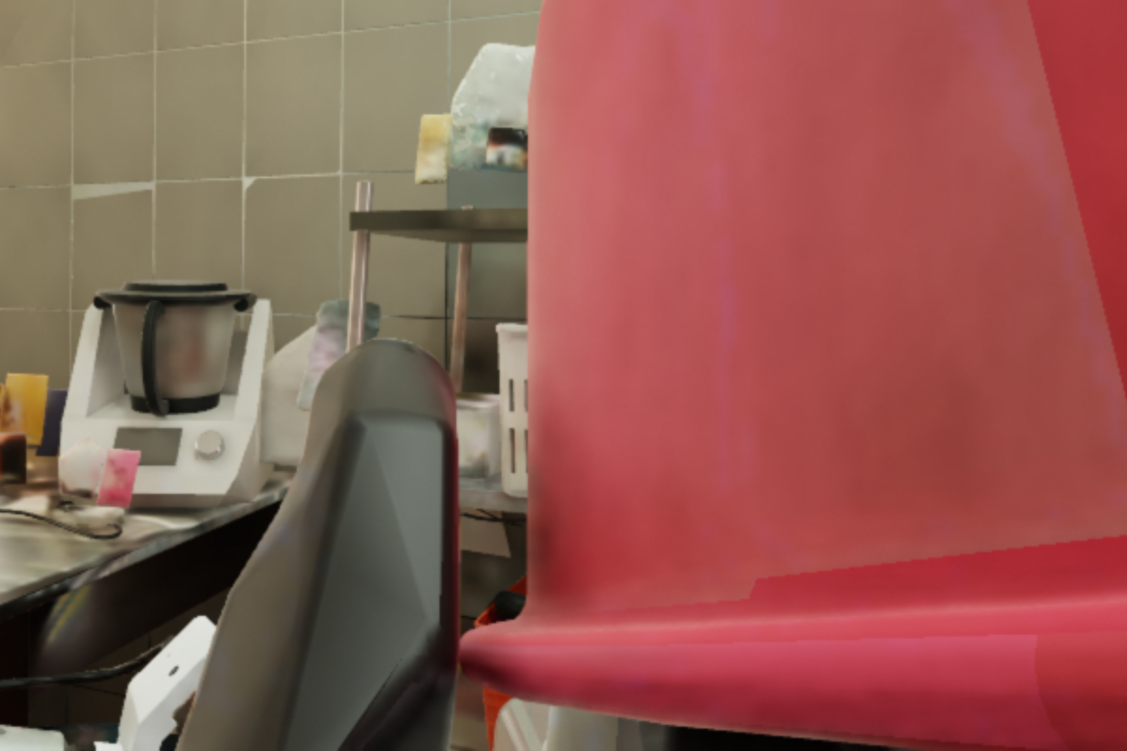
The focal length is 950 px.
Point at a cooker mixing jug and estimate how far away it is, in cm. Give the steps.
Position in the image: (168, 370)
Endpoints: (175, 280), (175, 414)
Size in pixels = 414 − 280 = 134 px
Physical size ≈ 21.3 cm
Depth = focal length × physical size / size in pixels = 950 × 21.3 / 134 = 151.0 cm
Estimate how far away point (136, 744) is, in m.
0.426
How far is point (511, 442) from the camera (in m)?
1.115
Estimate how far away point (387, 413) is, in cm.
7.2
